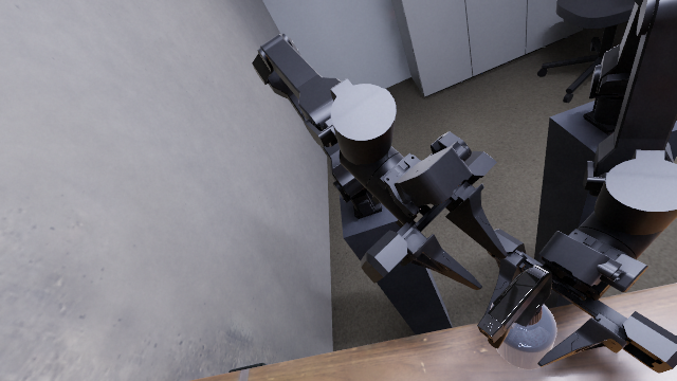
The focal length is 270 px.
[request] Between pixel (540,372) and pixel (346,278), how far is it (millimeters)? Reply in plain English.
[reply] 1253 mm
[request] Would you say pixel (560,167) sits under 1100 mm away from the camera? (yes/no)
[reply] yes
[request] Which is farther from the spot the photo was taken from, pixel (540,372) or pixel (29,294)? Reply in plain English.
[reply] It's pixel (29,294).
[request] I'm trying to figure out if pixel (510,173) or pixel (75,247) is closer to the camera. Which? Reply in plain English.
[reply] It's pixel (75,247).
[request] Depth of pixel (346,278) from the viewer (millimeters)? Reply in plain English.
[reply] Around 1543 mm.
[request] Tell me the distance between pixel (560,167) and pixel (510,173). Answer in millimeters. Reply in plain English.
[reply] About 1041 mm, straight-line.
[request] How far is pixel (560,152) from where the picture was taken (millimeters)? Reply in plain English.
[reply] 601 mm.
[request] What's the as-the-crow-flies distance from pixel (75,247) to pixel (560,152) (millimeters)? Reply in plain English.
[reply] I get 1009 mm.
